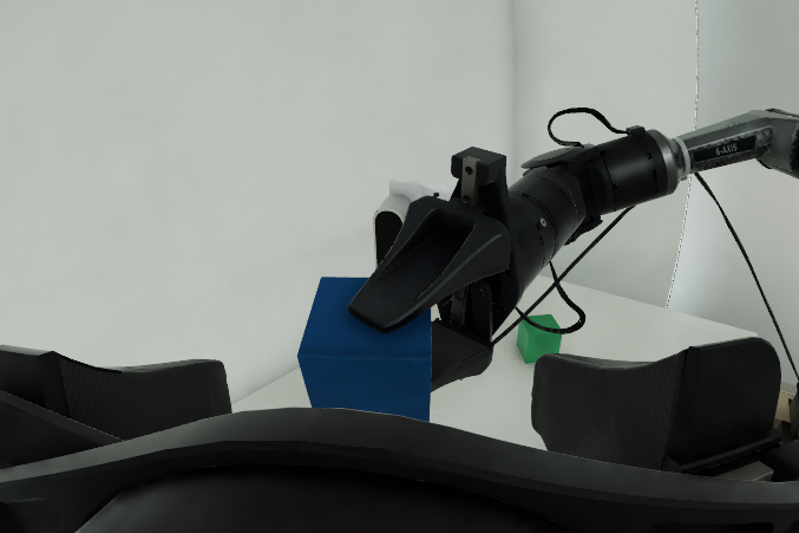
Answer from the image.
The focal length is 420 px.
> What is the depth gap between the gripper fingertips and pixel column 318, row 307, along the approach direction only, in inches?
2.3 inches
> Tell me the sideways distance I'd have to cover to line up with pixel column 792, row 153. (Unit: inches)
12.9 inches to the right
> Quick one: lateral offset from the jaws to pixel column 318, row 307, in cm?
2.8 centimeters to the left
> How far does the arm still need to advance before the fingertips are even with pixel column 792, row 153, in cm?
12.1 centimeters
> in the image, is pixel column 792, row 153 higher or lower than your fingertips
higher
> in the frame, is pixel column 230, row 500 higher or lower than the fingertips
lower
